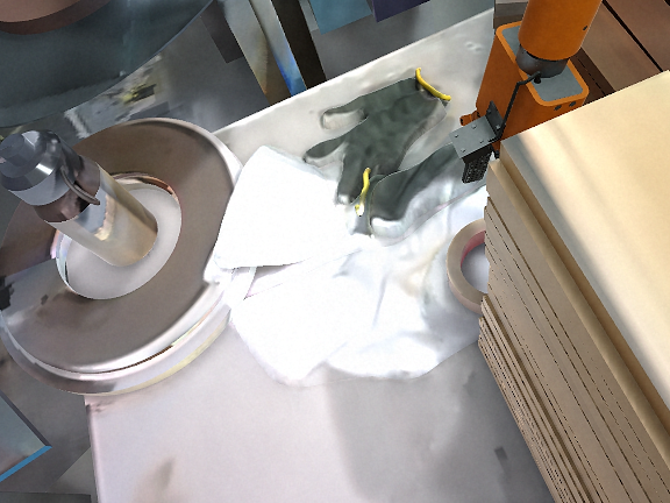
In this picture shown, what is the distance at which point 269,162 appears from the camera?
78.2 centimetres

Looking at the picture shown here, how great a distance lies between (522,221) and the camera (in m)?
0.297

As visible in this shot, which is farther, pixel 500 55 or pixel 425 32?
pixel 425 32

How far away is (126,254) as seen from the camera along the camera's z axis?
2.484 ft

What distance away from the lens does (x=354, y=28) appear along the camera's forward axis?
49.76 inches

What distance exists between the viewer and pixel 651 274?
0.255 meters

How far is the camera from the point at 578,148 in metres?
0.288

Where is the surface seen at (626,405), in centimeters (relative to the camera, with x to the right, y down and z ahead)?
(13.1, 7.0, 25.8)

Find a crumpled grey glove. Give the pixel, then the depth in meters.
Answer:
[436,182], 0.701 meters

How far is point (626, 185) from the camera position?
27.5cm

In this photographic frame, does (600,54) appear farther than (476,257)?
No

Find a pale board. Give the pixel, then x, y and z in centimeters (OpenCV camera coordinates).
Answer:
(501, 268), at (11.3, 1.1, 38.7)

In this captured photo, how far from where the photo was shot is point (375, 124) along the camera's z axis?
771mm

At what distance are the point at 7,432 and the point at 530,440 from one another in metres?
0.719

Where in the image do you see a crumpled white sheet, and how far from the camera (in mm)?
(327, 319), 684 mm

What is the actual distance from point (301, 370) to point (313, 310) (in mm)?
76

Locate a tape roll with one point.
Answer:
(469,235)

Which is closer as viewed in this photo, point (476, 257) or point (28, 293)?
point (476, 257)

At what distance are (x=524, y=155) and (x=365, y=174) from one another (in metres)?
0.430

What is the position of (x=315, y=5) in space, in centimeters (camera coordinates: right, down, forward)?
(-4.1, -51.5, 117.9)

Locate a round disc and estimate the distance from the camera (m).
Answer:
[25,298], 0.774 m

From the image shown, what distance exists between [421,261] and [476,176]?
0.131 metres
